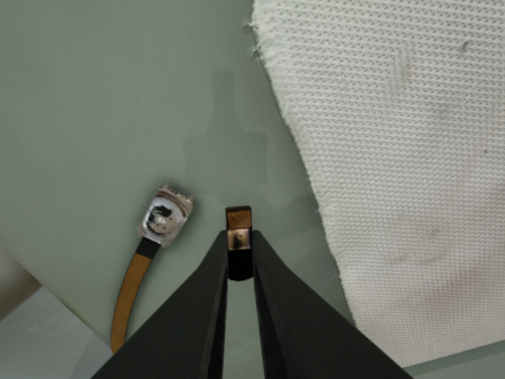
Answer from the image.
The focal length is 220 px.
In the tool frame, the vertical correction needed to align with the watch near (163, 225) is 16 mm down.
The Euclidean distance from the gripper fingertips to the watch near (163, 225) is 58 mm.
